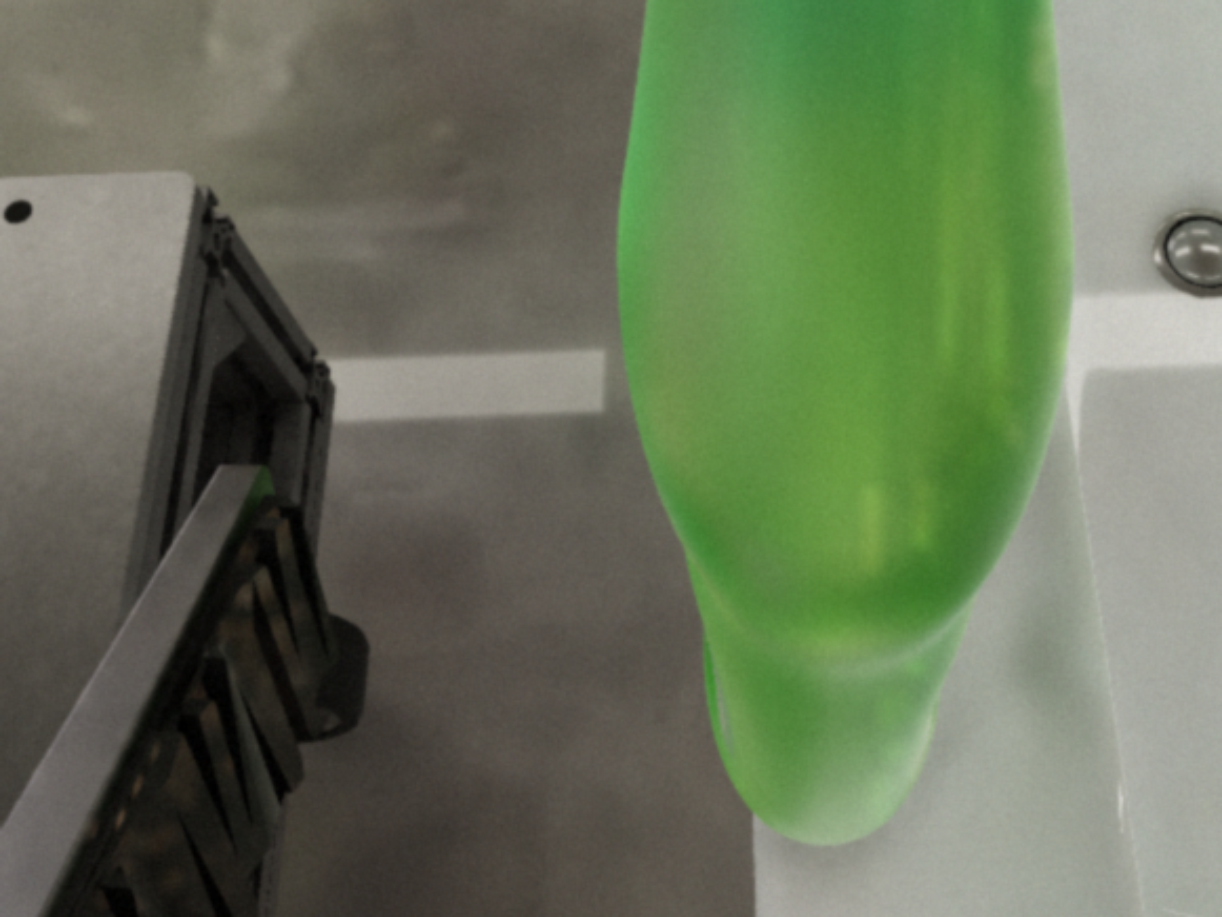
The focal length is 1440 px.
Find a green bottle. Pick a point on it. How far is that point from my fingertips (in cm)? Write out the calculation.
Where the fingertips would meet: at (889, 562), depth ≈ 12.2 cm
Green bottle: at (869, 360), depth ≈ 10.6 cm
Ahead = object depth − fingertip depth = 10.6 − 12.2 = -1.6 cm
Right of the fingertips ≈ -0.2 cm
Down from the fingertips ≈ -1.8 cm
Straight-line distance = √(ahead² + right² + down²) = √((-1.6)² + (-0.2)² + (-1.8)²) = 2.4 cm
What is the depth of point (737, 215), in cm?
10.4
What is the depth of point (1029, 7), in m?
0.105
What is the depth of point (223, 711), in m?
0.102
